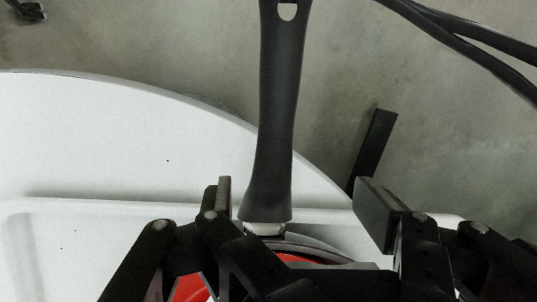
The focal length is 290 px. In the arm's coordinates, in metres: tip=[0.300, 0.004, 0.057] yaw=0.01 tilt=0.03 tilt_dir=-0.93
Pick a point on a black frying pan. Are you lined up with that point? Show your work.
Black frying pan: at (286, 51)
Going straight down, the gripper lands at: (282, 167)
Offset right in the picture ~ -0.004 m
Offset up in the picture ~ 0.075 m
Picture right, in the arm's axes = (cos(yaw), sin(yaw)) = (cos(0.01), sin(0.01)) = (1.000, 0.010)
Picture up, in the arm's axes = (-sin(yaw), cos(yaw)) = (-0.010, 1.000)
Move = offset right * picture right + offset up * picture up = -0.004 * (1.000, 0.010) + 0.075 * (-0.010, 1.000) = (-0.005, 0.075) m
Target = tip + move = (0.300, 0.004) + (-0.005, 0.075) = (0.295, 0.079) m
Length of the move = sqrt((-0.005)**2 + 0.075**2) = 0.075 m
Lined up (within 0.02 m)? 0.075 >= 0.02, so no
